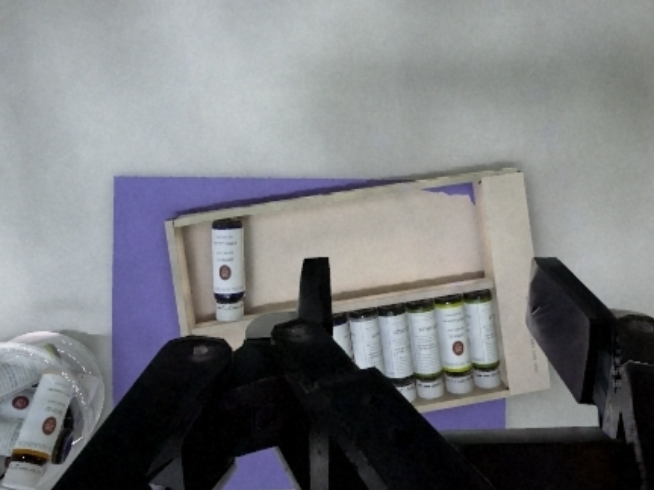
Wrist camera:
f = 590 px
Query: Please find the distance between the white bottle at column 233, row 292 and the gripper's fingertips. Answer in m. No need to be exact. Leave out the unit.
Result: 0.31
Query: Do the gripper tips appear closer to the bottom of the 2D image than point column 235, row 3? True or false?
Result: True
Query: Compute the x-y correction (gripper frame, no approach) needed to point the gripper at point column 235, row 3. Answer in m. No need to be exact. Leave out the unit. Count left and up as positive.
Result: 0.09, 0.08
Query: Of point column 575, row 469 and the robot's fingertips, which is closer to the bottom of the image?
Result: Point column 575, row 469
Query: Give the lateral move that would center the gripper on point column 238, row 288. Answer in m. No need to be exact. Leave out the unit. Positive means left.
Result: 0.09
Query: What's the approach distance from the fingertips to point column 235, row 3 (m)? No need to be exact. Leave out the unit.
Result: 0.35
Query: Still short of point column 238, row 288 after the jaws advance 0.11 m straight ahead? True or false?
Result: True
